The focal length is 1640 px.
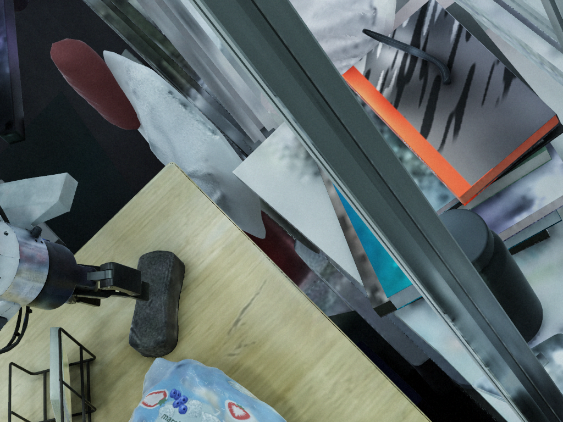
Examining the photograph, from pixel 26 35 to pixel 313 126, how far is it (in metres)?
2.272

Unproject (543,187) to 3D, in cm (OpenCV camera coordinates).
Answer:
(29.2, -2.6, 182.4)

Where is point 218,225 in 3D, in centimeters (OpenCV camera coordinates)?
(-7.7, 1.7, 201.1)

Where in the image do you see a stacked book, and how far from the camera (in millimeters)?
(493, 121), 1808 millimeters

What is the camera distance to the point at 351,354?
1868 millimetres

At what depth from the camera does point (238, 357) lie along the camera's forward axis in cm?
192.1

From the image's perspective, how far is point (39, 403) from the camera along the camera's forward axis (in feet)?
6.550

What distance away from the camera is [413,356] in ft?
8.290

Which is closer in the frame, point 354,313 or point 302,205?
point 302,205

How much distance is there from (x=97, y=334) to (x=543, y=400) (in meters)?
0.608

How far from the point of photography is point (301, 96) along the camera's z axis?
3.556ft

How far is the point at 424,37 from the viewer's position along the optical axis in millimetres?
1890

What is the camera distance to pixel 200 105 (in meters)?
2.369

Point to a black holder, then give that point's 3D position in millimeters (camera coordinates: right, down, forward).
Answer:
(88,377), at (-233, 202, 1981)

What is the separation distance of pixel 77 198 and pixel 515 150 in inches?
56.52

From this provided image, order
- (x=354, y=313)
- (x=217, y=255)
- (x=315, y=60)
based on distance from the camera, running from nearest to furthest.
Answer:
(x=315, y=60) < (x=217, y=255) < (x=354, y=313)

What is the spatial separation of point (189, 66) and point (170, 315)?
0.565m

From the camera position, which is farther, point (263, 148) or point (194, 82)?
point (194, 82)

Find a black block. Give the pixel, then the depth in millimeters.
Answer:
[150, 329], 1946 millimeters

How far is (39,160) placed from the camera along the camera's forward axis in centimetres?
314.7
